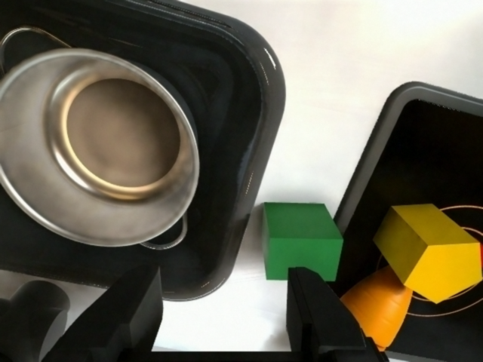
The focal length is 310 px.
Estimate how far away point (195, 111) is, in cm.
22.1
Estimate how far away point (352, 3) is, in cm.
14.4
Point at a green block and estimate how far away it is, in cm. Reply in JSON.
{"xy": [290, 224], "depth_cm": 16.4}
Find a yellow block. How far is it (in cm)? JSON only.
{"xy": [410, 236], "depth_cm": 16.1}
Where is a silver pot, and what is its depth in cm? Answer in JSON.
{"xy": [61, 131], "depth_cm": 22.5}
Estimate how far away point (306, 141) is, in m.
0.172
